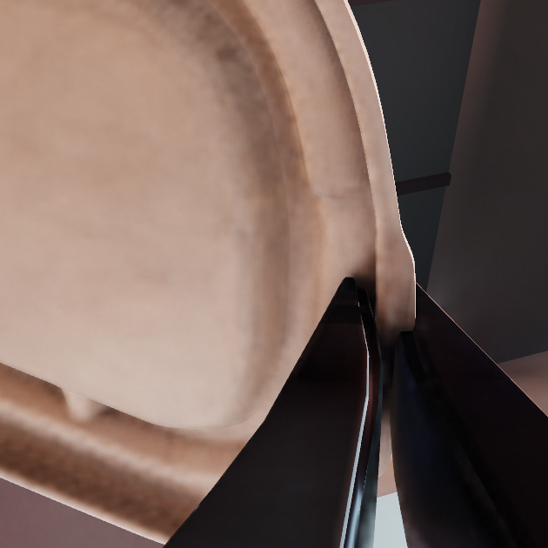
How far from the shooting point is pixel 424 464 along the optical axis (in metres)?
0.077

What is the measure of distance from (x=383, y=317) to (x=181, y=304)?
38 mm

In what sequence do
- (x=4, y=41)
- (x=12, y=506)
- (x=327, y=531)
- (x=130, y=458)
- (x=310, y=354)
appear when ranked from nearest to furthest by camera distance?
(x=327, y=531) → (x=310, y=354) → (x=4, y=41) → (x=130, y=458) → (x=12, y=506)

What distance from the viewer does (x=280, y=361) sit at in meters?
0.120

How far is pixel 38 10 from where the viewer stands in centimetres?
10.2

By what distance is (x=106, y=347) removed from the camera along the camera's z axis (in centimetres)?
13.1

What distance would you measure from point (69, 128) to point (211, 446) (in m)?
0.063

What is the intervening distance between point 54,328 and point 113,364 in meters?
0.012

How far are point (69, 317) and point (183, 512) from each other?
0.044 metres

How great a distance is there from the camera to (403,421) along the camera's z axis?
0.277 ft

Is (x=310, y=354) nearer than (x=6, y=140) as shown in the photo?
Yes

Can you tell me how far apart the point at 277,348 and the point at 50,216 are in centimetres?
4.0

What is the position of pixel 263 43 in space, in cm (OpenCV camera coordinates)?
(-0.1, -2.8, 9.3)

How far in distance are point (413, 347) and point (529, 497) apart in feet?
0.084

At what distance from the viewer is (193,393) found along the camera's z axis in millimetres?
127

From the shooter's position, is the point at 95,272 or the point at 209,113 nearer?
the point at 209,113

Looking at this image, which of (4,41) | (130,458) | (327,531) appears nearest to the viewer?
(327,531)

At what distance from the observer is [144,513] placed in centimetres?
15.0

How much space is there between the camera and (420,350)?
0.083 metres

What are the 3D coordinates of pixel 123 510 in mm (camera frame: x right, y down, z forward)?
(-28, 44, 150)

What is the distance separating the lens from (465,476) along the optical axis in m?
0.066

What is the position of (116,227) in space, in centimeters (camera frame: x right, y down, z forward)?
(-2.3, -0.7, 11.4)

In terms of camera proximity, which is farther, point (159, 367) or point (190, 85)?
point (159, 367)
